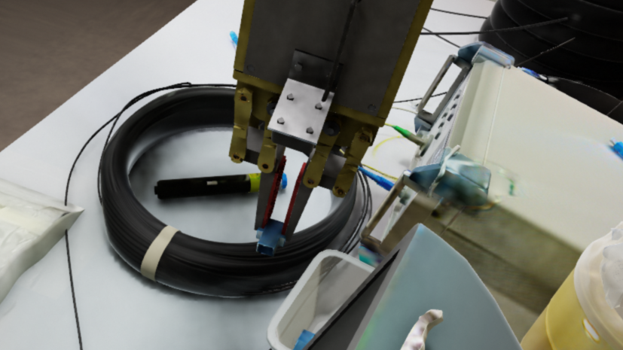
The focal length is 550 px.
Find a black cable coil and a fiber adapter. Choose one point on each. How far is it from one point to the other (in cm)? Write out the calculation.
Black cable coil: pixel (206, 106), depth ~ 72.1 cm
Fiber adapter: pixel (273, 228), depth ~ 39.0 cm
Difference across the image ~ 16.2 cm
Depth difference = 72.1 - 39.0 = 33.1 cm
Distance = sqrt(difference across the image**2 + depth difference**2) = sqrt(16.2**2 + 33.1**2) = 36.9 cm
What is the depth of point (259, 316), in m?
0.531
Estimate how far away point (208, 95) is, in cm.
71.7
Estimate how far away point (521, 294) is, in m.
0.482
